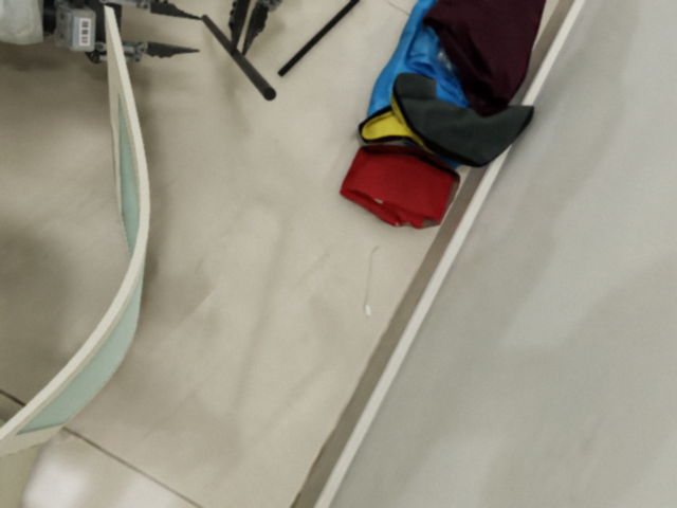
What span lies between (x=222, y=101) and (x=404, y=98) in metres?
0.276

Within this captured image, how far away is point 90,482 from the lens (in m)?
0.965

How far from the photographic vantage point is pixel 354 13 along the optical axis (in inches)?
47.93

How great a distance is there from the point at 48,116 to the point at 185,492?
1.831 ft

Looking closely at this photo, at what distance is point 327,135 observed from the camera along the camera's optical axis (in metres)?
1.158

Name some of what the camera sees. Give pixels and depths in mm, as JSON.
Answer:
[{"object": "red cloth", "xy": [382, 180], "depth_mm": 1114}, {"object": "cream teal cabinet", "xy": [127, 147], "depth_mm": 639}, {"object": "grey cloth", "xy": [452, 127], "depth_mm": 1088}, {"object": "black rod", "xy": [207, 21], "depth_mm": 972}]

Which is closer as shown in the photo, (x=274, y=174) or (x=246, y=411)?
(x=246, y=411)

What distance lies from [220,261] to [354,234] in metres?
0.211

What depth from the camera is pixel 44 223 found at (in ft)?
3.335

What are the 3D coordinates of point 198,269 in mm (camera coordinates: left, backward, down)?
(201, -1060, 22)

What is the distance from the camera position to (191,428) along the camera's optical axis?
101.3cm

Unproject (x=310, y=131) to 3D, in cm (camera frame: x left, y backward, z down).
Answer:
(4.4, -115.2, -19.1)

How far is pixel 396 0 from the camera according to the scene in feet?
4.081

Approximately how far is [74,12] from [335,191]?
1.626 ft

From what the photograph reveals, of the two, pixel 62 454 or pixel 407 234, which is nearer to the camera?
pixel 62 454

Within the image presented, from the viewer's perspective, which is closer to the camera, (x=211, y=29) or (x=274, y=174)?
(x=211, y=29)

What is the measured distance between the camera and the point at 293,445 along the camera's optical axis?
104.5cm

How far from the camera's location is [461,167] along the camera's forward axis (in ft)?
3.974
